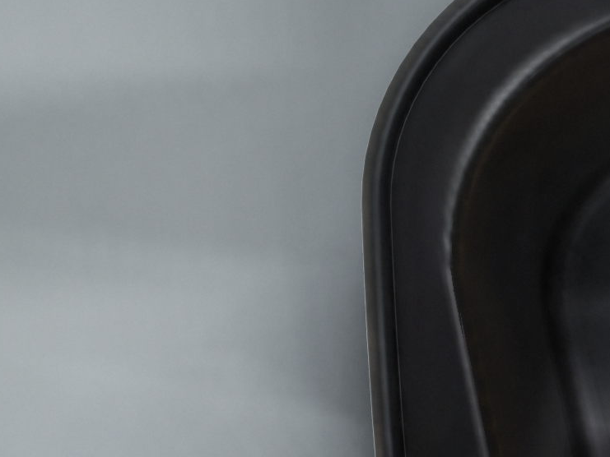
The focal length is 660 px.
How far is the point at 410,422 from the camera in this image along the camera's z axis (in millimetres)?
100

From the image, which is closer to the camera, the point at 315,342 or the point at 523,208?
the point at 523,208

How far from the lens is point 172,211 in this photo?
183mm

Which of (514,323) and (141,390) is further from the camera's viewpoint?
(141,390)

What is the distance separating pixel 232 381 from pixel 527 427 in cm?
8.6

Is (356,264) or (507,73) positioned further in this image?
(356,264)

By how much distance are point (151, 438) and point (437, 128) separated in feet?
0.411

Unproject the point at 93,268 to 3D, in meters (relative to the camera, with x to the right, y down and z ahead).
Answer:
(-0.060, 0.011, 0.191)

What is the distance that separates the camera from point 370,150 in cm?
10.1

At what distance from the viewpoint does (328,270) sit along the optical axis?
167mm

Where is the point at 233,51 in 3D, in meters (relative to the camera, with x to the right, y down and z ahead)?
(-0.019, -0.048, 0.180)

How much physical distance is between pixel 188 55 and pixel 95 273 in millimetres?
67

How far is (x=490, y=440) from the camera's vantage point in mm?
96

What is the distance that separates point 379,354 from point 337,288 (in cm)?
6.7

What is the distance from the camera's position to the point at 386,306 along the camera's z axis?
3.91 inches

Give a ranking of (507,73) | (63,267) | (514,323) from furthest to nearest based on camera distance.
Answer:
1. (63,267)
2. (514,323)
3. (507,73)

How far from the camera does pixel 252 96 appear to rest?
17.7cm

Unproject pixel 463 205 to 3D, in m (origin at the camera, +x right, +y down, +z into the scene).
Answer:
(0.024, -0.004, 0.099)

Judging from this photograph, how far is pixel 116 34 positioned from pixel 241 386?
106mm

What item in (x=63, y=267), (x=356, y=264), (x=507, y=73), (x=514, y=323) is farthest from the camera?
(x=63, y=267)

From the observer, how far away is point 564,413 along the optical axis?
0.453 feet

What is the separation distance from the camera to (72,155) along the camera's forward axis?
0.643 feet
